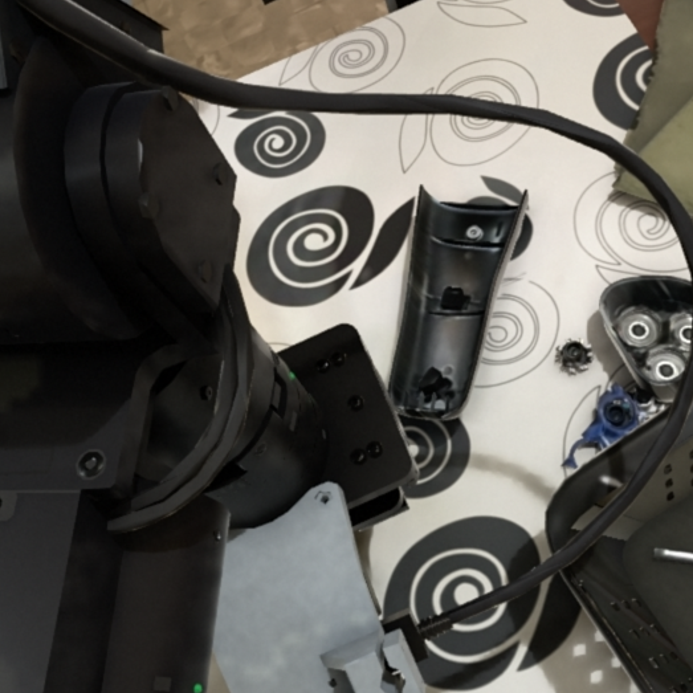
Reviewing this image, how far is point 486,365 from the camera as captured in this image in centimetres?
41.6

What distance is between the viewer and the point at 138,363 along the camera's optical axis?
0.625 ft

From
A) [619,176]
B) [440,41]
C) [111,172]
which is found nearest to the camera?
[111,172]

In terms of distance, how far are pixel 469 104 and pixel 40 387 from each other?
0.13 meters

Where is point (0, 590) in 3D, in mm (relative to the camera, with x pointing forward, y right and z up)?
(177, -67, -48)

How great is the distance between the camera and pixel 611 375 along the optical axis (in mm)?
397

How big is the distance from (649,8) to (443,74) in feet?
0.39

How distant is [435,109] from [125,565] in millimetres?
137

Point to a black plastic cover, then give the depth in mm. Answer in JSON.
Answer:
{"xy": [459, 261], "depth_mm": 442}

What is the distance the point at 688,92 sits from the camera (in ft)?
1.48

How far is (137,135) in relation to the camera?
0.500ft

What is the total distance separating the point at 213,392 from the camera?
22.6cm

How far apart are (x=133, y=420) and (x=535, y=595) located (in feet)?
0.76

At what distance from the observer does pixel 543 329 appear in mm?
416

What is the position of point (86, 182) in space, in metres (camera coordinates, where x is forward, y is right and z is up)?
(0.153, -0.042, 0.027)

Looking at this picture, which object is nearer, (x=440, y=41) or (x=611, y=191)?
(x=611, y=191)

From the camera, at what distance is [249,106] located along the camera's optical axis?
19.5 cm

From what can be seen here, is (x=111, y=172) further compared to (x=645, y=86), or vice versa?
(x=645, y=86)
